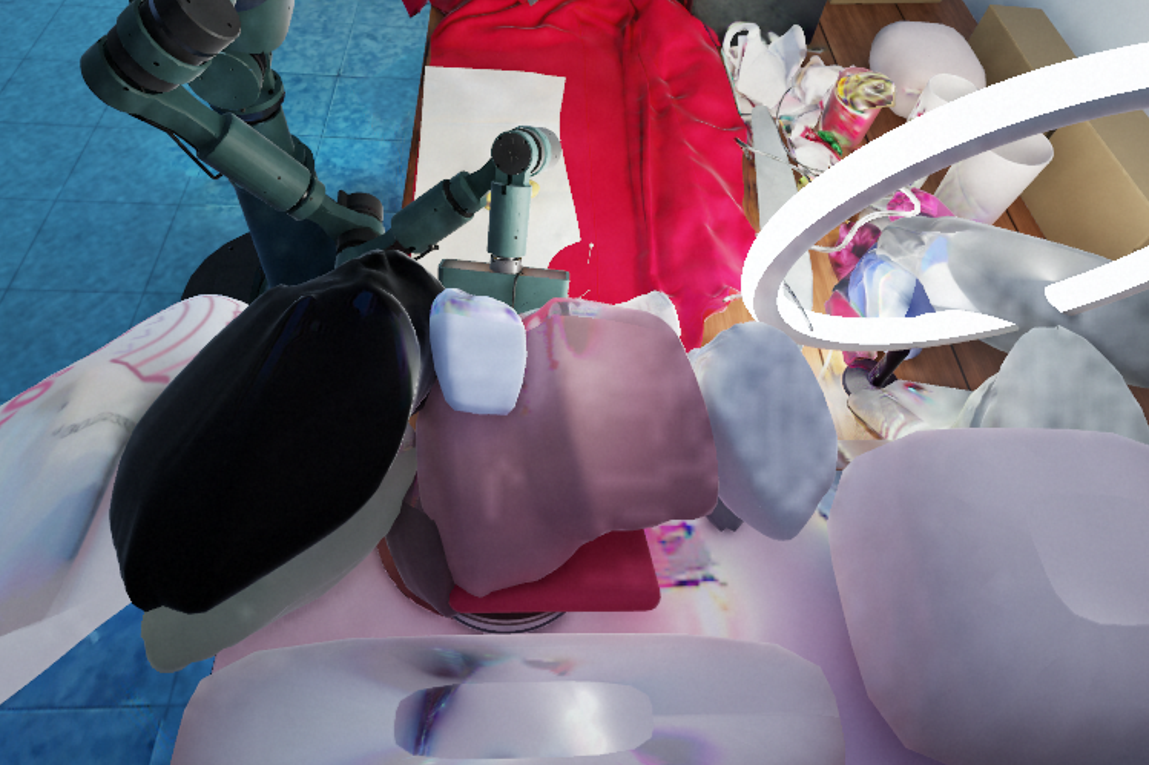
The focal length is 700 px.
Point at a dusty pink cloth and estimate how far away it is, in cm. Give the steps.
Pixel: (499, 508)
Opposite edges: (419, 487), (697, 381)
Size in pixels = √((697 − 419)² + (487 − 381)²) = 298 px
Physical size ≈ 24.3 cm
Distance from the camera = focal length × physical size ÷ size in pixels = 700 × 24.3 ÷ 298 = 57.1 cm
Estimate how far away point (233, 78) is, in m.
1.094
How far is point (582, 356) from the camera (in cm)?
54.9
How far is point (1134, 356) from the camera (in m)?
0.866
